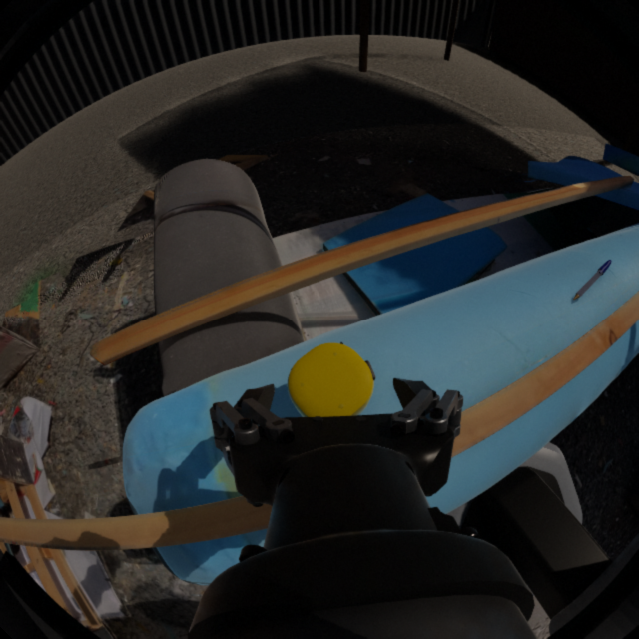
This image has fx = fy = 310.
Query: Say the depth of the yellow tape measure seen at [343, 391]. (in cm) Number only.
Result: 21.1
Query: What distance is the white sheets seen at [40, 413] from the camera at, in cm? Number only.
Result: 91.8
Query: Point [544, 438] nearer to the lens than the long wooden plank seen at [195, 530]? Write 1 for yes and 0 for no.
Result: 0
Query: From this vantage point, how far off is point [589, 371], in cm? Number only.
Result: 25.8
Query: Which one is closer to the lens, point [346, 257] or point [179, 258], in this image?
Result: point [346, 257]
